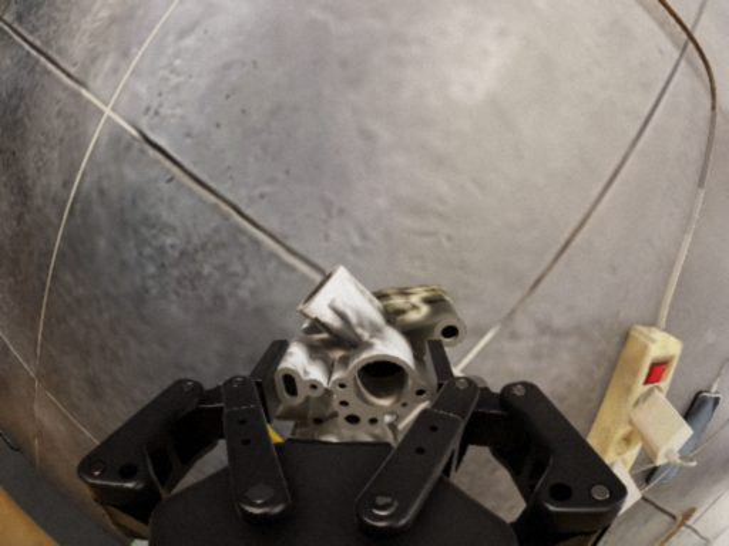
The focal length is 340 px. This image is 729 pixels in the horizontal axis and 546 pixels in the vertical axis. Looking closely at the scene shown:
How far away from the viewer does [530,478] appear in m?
0.081

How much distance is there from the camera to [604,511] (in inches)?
1.91

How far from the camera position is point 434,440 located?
75 millimetres

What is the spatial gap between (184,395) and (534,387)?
117 mm

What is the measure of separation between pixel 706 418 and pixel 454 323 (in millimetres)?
508

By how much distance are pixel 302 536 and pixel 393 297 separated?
0.135m

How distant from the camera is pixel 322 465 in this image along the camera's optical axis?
76 mm

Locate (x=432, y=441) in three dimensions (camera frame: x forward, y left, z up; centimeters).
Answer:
(7.5, -1.6, -4.1)

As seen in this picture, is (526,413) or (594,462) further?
(526,413)

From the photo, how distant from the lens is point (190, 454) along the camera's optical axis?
10.0 cm

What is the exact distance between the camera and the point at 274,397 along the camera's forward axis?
13.0 centimetres

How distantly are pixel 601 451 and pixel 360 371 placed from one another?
31.3 cm

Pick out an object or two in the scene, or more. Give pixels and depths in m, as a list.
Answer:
- white charger (652, 425): 0.214 m
- cream power strip (661, 356): 0.232 m
- power cord (694, 218): 0.214 m

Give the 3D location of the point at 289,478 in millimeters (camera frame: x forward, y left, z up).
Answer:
(71, 18, -50)

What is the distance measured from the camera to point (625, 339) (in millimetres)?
270

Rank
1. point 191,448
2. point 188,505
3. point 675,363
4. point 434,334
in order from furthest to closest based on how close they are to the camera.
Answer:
point 675,363 → point 434,334 → point 191,448 → point 188,505

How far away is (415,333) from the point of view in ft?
0.505

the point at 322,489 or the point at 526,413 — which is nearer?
the point at 322,489
